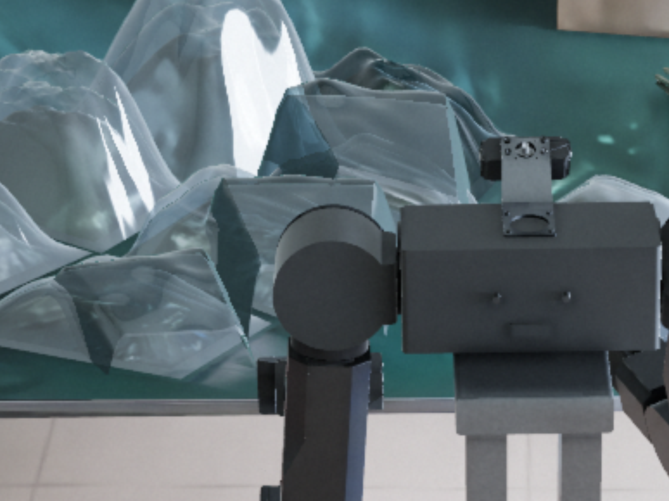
For the log: distance between the point at column 642, row 149 and the point at column 287, row 242, in m? Number only.
1.42
Between the point at column 490, row 277 and the point at column 159, row 450, which is further from where the shot was taken?
point at column 159, row 450
I'm wondering how far the point at column 496, row 106 is from the point at column 490, row 277. Use m. Number only.
1.56
